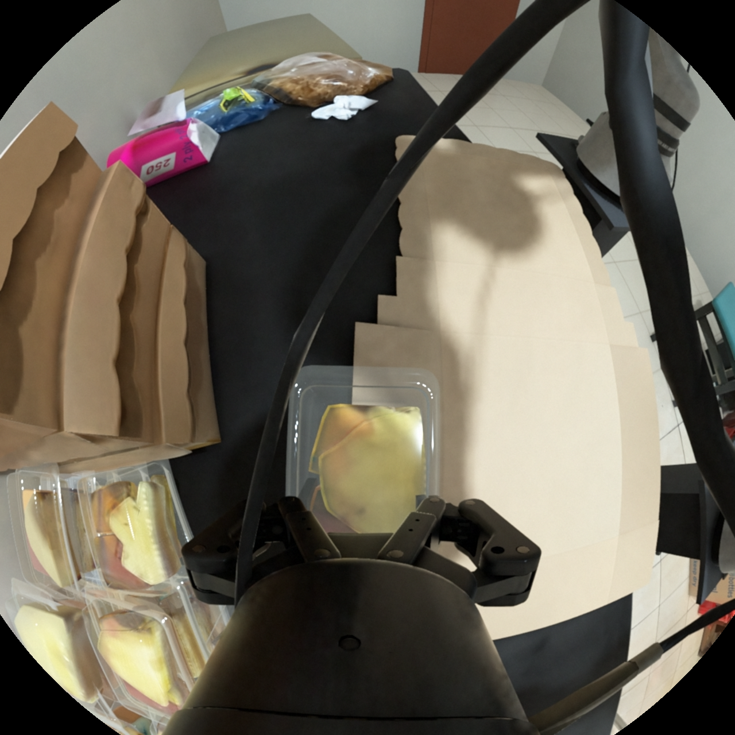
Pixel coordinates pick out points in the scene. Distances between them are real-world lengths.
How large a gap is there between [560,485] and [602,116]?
21.23 inches

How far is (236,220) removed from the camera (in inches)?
12.70

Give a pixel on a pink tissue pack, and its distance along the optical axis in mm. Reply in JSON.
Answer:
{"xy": [153, 166], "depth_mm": 318}

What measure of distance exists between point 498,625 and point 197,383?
0.358m

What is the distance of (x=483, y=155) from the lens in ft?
1.162

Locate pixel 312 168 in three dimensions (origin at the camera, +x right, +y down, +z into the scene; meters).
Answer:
(-0.074, -0.269, 0.347)

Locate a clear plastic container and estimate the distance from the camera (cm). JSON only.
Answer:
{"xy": [140, 618], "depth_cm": 11.4}

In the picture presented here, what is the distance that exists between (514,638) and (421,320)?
34.0cm

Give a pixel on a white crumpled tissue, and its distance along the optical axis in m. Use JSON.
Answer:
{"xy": [344, 107], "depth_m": 0.381}

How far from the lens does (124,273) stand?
0.153m

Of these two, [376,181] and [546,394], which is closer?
[546,394]

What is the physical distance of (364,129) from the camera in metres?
0.376

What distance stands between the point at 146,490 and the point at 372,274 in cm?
28.3

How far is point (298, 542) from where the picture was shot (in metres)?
0.101

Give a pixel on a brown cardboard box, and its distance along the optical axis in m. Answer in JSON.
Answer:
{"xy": [198, 425], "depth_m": 0.221}

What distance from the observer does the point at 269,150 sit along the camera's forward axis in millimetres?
364

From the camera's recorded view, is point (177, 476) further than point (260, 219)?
No

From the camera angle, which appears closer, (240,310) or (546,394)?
(546,394)

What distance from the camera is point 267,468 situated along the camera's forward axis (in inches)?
3.80

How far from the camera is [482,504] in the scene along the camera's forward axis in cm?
13.5

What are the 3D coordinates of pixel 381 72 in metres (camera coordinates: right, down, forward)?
(0.030, -0.623, 0.430)
